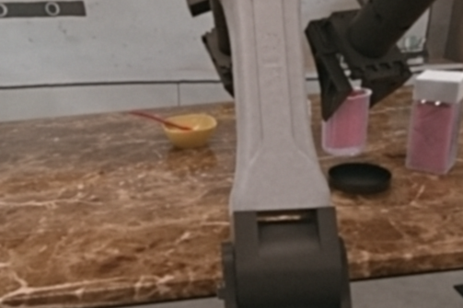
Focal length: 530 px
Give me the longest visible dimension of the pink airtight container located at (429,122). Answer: ~10.3 centimeters
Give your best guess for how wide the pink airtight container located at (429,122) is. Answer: ~7.3 centimeters
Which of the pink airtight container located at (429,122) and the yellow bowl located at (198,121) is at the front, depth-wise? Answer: The pink airtight container
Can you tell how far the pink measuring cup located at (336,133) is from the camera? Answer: ~68.6 centimeters
